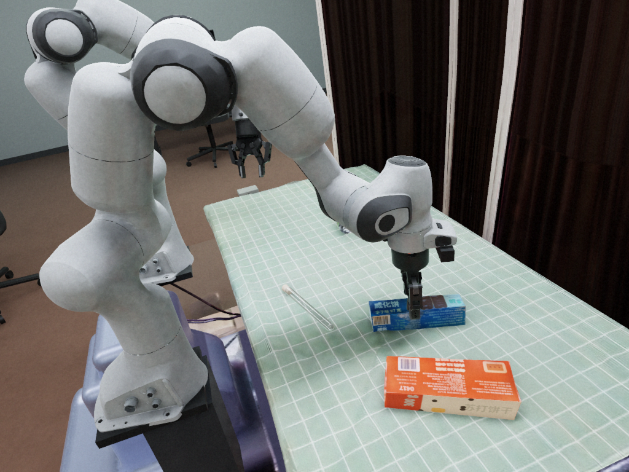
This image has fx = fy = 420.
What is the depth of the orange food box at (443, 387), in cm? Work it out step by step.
Physical span ≈ 22.2 cm
Endpoints: (384, 385), (517, 390)
Span in the image = √((517 - 384)² + (390 - 385)²) = 133 px
Depth = focal length · physical span / span in the image = 420 · 22.2 / 133 = 70.1 cm
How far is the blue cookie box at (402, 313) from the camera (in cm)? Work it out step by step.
Physical span ≈ 20.4 cm
Endpoints: (369, 316), (465, 309)
Span in the image = √((465 - 369)² + (316 - 309)²) = 96 px
Depth = focal length · physical span / span in the image = 420 · 20.4 / 96 = 89.2 cm
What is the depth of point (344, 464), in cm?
68.5
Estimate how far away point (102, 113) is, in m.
0.526
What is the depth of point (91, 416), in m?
1.297
